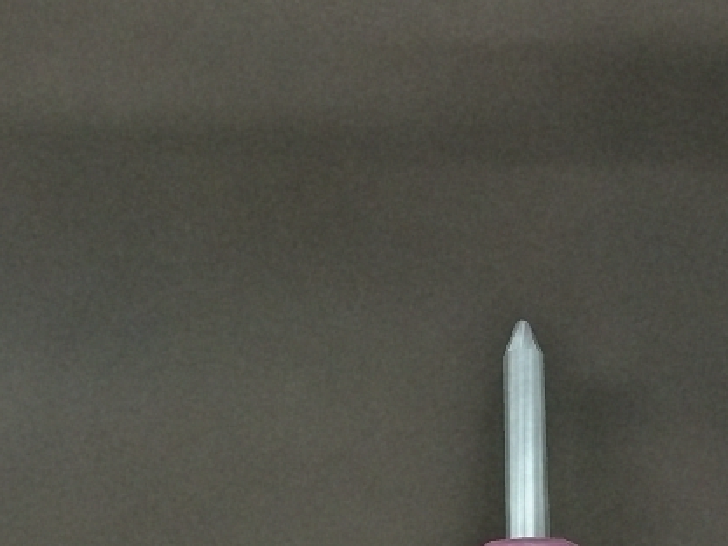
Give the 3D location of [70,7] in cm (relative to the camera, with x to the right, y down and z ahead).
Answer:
(-6.9, -6.5, 23.3)

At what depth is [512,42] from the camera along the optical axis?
0.686 feet

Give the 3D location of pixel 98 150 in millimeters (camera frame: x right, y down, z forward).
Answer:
(-59, -28, 219)

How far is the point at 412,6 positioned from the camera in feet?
0.71

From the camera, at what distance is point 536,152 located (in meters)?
0.20

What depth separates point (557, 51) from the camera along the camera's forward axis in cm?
20.6

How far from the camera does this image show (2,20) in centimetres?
23.5

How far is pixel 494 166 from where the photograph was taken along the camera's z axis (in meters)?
0.20

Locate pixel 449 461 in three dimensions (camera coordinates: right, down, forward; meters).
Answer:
(0.019, 0.040, 0.183)

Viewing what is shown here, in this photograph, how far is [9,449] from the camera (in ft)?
0.66

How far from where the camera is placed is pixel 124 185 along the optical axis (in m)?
0.22

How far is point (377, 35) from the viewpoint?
0.22 metres
